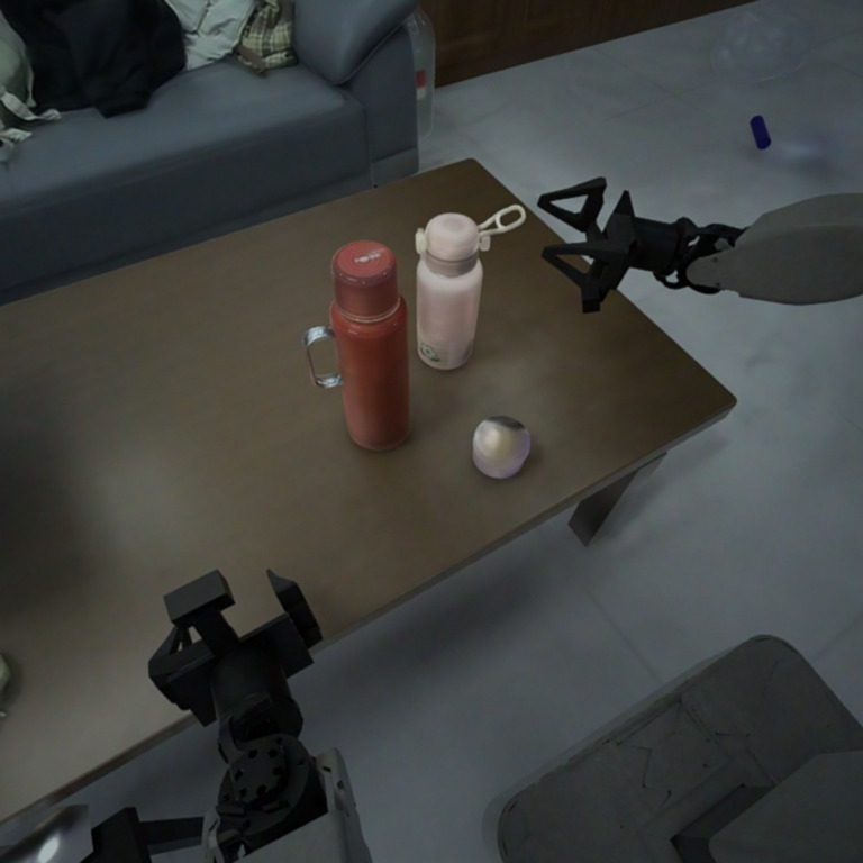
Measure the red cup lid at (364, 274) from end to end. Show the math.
Actual size ≈ 7.5 cm
Endpoints: (362, 241), (368, 322)
Size in pixels = √((368 - 362)² + (322 - 241)²) = 81 px
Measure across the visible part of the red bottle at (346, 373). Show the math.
Actual size ≈ 10.9 cm
Endpoints: (310, 376), (408, 370)
Size in pixels = √((408 - 310)² + (376 - 370)²) = 98 px
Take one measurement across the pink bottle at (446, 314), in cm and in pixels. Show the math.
Actual size ≈ 7.9 cm
Endpoints: (417, 314), (477, 314)
Size in pixels = 477 - 417 = 60 px
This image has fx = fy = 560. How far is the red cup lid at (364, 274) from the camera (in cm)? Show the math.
Distance = focal length × actual size / size in pixels = 560 × 7.5 / 81 = 51.9 cm
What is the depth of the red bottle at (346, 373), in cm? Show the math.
Distance = focal length × actual size / size in pixels = 560 × 10.9 / 98 = 62.3 cm
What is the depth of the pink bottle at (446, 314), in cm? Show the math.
Distance = focal length × actual size / size in pixels = 560 × 7.9 / 60 = 73.7 cm
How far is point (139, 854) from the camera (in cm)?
55.5
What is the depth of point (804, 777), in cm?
54.4
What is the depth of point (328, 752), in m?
0.383
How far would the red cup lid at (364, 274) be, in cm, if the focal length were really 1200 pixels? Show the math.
Distance = focal length × actual size / size in pixels = 1200 × 7.5 / 81 = 111.1 cm
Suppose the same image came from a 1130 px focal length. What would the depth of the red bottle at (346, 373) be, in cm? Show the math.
Distance = focal length × actual size / size in pixels = 1130 × 10.9 / 98 = 125.7 cm
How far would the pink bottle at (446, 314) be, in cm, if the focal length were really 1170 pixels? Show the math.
Distance = focal length × actual size / size in pixels = 1170 × 7.9 / 60 = 154.1 cm
